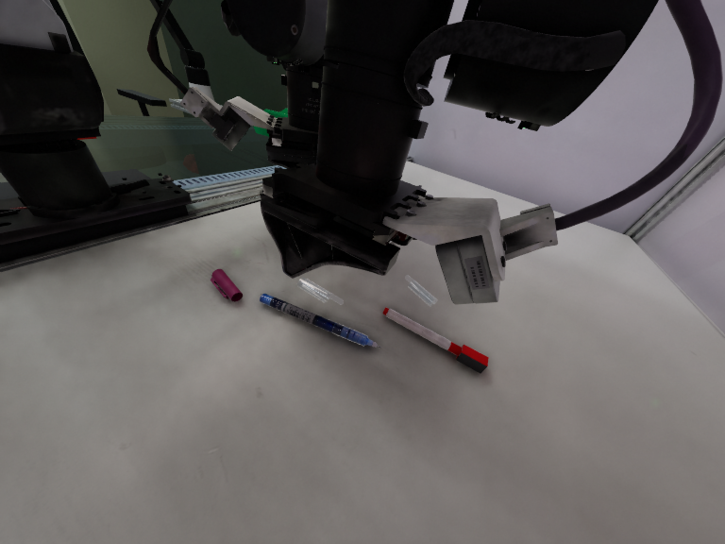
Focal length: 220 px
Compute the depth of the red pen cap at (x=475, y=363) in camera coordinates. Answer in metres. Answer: About 0.203 meters
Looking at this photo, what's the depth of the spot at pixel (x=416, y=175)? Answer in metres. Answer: About 0.725 meters
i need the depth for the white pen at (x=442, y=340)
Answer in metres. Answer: About 0.216 meters
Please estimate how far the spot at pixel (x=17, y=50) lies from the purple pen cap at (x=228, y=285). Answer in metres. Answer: About 0.209 meters
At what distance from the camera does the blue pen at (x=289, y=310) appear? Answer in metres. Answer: About 0.212 meters
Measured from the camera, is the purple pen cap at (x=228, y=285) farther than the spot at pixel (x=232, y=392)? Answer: Yes
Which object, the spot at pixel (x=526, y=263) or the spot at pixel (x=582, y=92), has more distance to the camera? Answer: The spot at pixel (x=526, y=263)
